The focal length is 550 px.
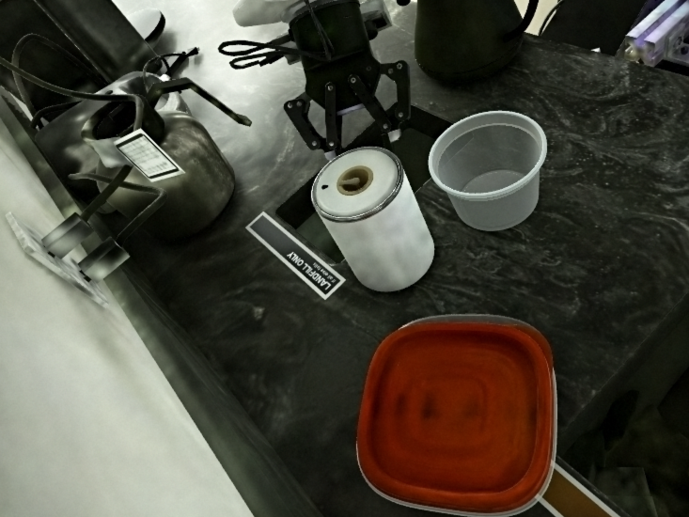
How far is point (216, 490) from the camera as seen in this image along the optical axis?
388mm

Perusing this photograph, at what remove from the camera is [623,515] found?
1.360ft

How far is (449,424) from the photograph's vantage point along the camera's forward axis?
1.465 ft

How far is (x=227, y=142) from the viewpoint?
0.87 metres

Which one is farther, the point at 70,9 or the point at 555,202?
the point at 70,9

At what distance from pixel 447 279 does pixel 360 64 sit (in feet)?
0.79

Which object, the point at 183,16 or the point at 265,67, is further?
the point at 183,16

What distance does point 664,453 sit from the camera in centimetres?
67.2

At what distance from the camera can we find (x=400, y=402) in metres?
0.47

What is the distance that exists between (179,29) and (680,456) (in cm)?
115.4

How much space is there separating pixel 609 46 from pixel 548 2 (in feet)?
4.92

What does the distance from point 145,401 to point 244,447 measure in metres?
0.09

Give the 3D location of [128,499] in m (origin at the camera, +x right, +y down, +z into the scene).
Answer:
(-0.104, 0.116, 0.268)

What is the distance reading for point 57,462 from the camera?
24.0cm

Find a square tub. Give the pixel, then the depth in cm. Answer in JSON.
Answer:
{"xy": [448, 319], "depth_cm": 50.5}

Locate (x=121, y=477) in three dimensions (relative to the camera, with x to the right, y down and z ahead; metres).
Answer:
(-0.113, 0.111, 0.281)

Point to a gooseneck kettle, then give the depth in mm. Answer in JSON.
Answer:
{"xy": [454, 27], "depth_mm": 697}

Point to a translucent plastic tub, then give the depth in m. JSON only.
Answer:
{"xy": [474, 177], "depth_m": 0.648}

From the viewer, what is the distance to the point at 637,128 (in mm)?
607

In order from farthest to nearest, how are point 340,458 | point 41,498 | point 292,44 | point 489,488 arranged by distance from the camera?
1. point 292,44
2. point 340,458
3. point 489,488
4. point 41,498
